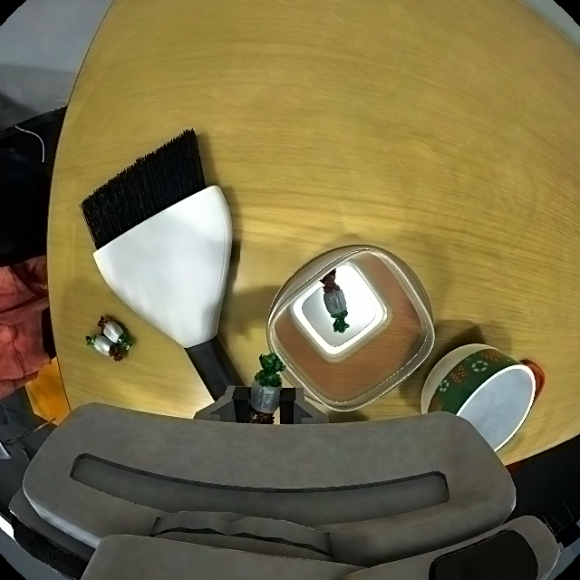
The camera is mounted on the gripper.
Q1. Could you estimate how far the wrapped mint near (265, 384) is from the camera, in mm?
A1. Its depth is about 150 millimetres.

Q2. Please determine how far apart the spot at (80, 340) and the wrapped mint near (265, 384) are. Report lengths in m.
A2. Estimated: 0.274 metres.

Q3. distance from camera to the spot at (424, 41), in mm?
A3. 194 millimetres or so.

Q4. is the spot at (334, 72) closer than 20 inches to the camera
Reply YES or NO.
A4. YES

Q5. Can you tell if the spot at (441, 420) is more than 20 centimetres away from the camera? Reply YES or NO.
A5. NO

